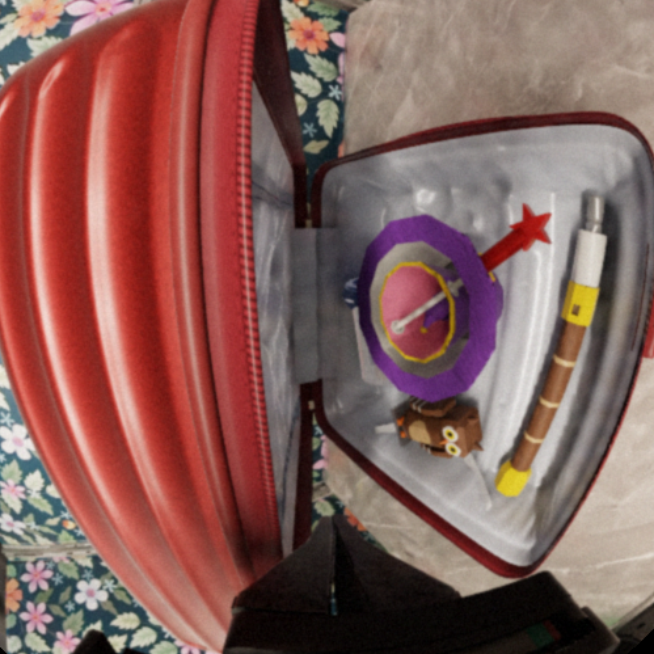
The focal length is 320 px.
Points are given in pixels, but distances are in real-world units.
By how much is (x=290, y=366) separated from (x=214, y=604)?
37.0 centimetres

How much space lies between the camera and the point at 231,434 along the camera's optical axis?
72mm

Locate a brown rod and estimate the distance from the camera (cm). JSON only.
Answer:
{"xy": [527, 446], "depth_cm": 28.1}

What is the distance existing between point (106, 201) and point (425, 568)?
2.385 ft

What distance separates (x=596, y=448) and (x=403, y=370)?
199 millimetres

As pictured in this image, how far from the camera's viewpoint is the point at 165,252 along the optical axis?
60 millimetres

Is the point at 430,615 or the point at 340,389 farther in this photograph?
the point at 340,389

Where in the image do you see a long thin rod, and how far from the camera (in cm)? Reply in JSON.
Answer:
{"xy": [520, 235], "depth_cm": 18.9}

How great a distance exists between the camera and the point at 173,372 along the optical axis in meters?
0.068

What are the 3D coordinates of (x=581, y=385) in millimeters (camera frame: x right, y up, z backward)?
(251, -64, -249)

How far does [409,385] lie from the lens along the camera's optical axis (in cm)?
30.7

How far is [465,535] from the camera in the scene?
11.66 inches

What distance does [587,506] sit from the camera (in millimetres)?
252

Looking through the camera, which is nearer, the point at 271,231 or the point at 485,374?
the point at 271,231

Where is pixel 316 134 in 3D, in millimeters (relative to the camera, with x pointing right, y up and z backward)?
(-18, 355, -526)

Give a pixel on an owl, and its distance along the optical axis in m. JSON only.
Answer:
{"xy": [433, 433], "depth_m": 0.353}

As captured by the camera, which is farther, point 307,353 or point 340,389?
point 340,389

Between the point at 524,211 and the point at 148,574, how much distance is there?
0.300m

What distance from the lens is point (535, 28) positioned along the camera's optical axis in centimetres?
19.3

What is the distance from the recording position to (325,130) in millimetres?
531
